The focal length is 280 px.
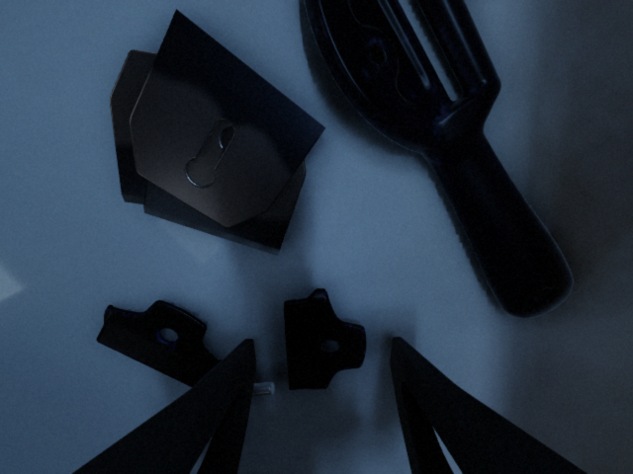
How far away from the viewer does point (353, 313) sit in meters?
0.109

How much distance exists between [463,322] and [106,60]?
0.144m

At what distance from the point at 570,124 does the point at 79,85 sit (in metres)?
0.141

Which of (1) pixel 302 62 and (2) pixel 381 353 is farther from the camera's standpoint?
(2) pixel 381 353

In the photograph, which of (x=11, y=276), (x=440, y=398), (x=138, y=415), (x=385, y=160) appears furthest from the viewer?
(x=138, y=415)

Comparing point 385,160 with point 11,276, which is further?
point 11,276

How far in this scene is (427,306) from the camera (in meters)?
0.107

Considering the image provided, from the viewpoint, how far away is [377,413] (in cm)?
13.1

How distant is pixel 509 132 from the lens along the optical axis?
3.20 inches

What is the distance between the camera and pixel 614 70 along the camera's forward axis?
0.074m

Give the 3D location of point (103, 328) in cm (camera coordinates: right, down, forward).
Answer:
(-8.1, 3.5, 11.0)

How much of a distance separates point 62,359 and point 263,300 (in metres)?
0.092

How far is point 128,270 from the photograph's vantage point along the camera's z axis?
0.103 m

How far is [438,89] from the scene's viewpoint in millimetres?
75

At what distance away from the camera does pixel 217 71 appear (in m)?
0.073

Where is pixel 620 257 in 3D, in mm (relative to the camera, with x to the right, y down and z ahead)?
(109, 7, 96)

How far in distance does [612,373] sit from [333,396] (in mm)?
123
